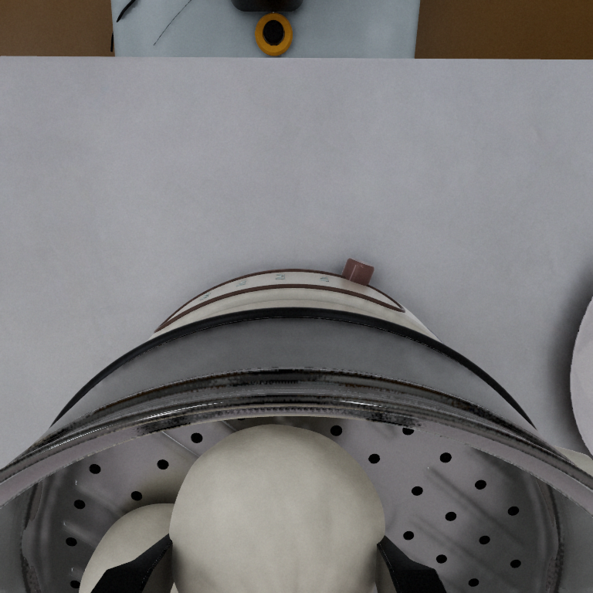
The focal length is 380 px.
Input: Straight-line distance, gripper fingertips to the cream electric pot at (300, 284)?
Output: About 13.5 cm straight-line.
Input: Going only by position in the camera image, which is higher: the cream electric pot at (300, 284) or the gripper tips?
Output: In the camera image, the cream electric pot at (300, 284) appears higher than the gripper tips.
